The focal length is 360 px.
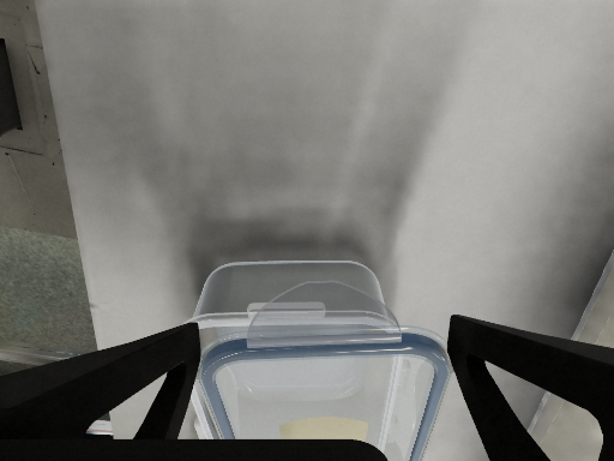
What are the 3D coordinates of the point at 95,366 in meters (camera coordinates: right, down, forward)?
(-0.041, 0.026, 0.069)

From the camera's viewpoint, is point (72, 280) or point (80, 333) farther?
point (80, 333)

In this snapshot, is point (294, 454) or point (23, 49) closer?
point (294, 454)

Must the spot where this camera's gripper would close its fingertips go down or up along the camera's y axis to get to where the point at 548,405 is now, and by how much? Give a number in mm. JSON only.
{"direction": "down", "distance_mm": 70}

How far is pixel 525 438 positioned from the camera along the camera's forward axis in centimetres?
9.3

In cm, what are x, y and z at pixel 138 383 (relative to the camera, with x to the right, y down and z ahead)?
(-3.9, 3.5, 8.2)

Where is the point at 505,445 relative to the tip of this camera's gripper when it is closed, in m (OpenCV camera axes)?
(0.045, 0.019, -0.033)

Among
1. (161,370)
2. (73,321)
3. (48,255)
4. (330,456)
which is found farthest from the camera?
(73,321)

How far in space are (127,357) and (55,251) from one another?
110.3cm

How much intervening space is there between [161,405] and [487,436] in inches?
3.63

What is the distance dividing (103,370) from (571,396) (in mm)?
91

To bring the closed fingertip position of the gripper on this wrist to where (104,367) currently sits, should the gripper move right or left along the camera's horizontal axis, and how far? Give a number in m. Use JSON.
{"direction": "left", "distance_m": 0.045}

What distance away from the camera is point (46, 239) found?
0.95 m

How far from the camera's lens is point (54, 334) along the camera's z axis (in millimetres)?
1164

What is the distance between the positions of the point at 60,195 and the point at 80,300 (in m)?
0.63

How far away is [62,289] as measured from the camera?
41.43 inches

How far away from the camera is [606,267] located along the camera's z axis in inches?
6.58

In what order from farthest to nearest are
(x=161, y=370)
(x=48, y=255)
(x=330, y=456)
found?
(x=48, y=255) → (x=161, y=370) → (x=330, y=456)

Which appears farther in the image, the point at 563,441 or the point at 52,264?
the point at 52,264

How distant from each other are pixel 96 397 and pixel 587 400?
0.09 meters

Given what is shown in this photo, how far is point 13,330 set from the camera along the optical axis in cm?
115.4

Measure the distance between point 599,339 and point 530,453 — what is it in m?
0.12

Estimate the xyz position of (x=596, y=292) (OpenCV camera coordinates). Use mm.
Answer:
(142, 30, 175)

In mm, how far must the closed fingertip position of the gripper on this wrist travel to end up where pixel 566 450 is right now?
228

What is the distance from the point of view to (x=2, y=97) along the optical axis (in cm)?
47.2

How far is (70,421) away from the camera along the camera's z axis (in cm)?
6.0

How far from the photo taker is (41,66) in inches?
18.55
